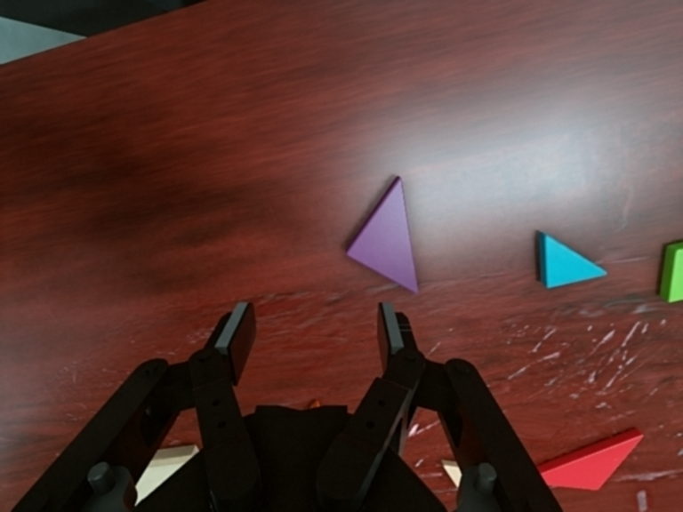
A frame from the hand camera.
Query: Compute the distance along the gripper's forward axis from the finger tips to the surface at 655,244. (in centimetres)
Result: roughly 9.0 centimetres
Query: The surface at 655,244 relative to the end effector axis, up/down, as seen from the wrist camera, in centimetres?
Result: up: 0.4 centimetres
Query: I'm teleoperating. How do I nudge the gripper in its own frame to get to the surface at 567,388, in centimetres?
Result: right: 23.2 centimetres; down: 14.7 centimetres; forward: 9.1 centimetres
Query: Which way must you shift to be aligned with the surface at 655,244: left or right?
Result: right
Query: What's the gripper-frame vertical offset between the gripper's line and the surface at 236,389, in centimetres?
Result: down: 14.5 centimetres
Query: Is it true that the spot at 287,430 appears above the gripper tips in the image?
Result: no
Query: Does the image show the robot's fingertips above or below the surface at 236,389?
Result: above
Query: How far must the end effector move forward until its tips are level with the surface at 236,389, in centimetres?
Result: roughly 8.7 centimetres
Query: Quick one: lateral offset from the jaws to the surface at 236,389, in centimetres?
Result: left: 8.7 centimetres
